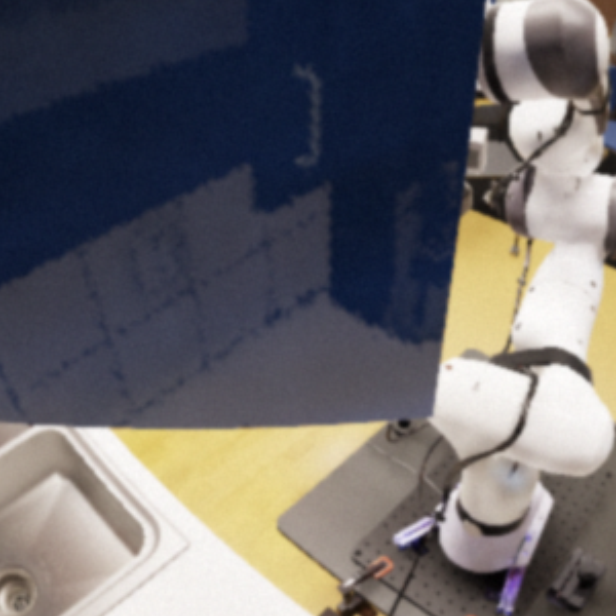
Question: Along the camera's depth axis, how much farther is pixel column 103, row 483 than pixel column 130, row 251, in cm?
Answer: 73.0cm.

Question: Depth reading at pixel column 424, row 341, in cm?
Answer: 37.9cm.

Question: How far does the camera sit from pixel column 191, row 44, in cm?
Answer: 25.5cm.

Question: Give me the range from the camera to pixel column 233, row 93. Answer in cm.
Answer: 27.1cm.

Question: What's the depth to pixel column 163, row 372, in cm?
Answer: 39.1cm.

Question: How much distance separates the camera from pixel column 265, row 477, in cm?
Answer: 205.9cm.

